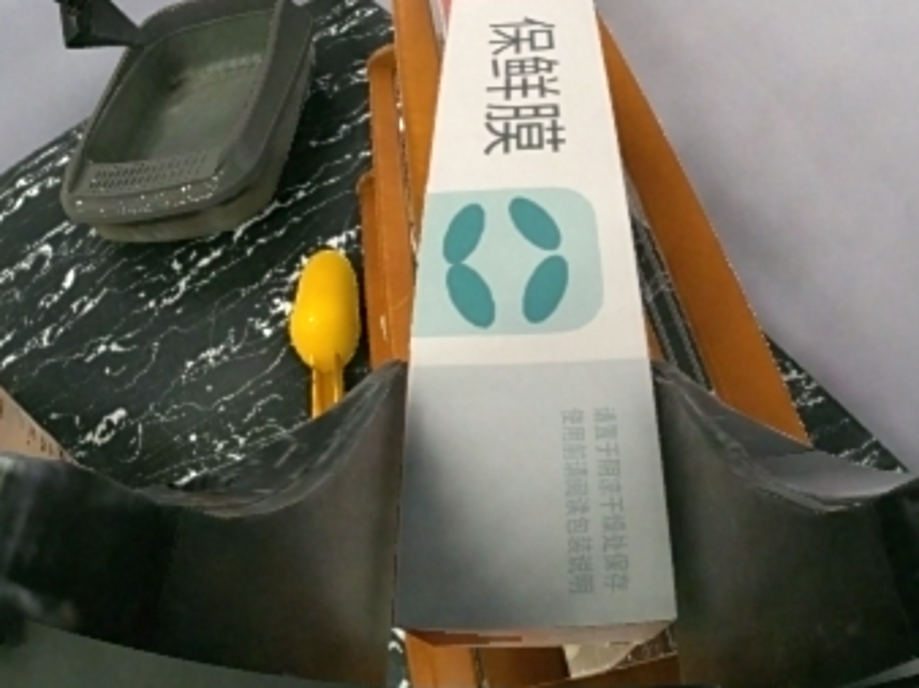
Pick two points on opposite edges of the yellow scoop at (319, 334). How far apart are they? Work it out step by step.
True size ≈ 5.6 cm
Opposite edges: (291, 334), (358, 334)
Size in pixels = 358 - 291 = 67 px
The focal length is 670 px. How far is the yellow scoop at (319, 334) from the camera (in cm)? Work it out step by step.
Distance = focal length · true size / size in pixels = 670 · 5.6 / 67 = 56.0 cm
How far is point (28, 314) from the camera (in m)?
0.606
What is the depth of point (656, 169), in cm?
25.2
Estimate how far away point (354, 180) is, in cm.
68.5
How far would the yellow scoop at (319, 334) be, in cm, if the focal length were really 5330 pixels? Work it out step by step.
Distance = focal length · true size / size in pixels = 5330 · 5.6 / 67 = 445.5 cm
